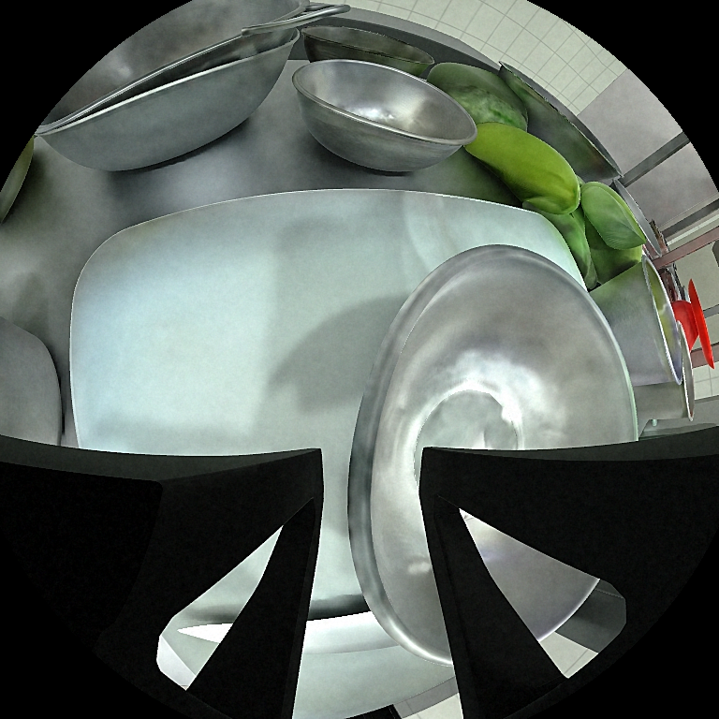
What distance separates the small steel bowl at pixel <404, 121> from the camera, in centimetres? Use a full sentence. -> The distance between the lens and the small steel bowl at pixel <404, 121> is 20 cm.
What's the distance from my viewpoint to the point at <462, 157>, in centimetres? Use a full sentence. -> Seen from the camera, the point at <462, 157> lies at a depth of 23 cm.
Find which of the point at <540, 186> and the point at <416, 251> lies farther from the camera. Use a full sentence. -> From the camera's viewpoint, the farther of the point at <540, 186> and the point at <416, 251> is the point at <540, 186>.
Which one is closer up, the point at <403, 103> or the point at <547, 431>? Use a full sentence. -> Checking the point at <403, 103> against the point at <547, 431>, the one with less depth is the point at <547, 431>.
